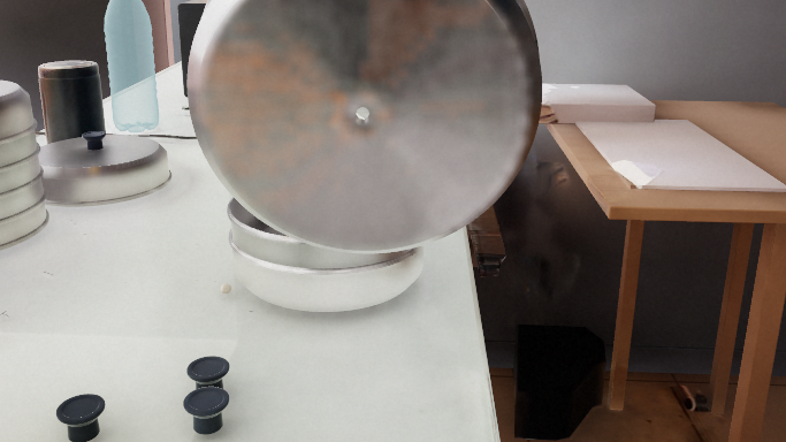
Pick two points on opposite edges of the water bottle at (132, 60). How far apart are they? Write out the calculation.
Actual size ≈ 6.0 cm
Opposite edges: (108, 63), (154, 58)
Size in the image = √((154 − 108)² + (63 − 58)²) = 46 px
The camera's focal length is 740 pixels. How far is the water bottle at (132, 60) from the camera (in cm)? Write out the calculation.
Depth = focal length × actual size ÷ size in the image = 740 × 6.0 ÷ 46 = 96.5 cm
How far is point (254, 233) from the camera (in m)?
0.517
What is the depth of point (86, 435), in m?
0.393
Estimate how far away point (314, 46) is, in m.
0.291
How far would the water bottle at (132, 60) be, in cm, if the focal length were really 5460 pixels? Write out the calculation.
Depth = focal length × actual size ÷ size in the image = 5460 × 6.0 ÷ 46 = 712.2 cm
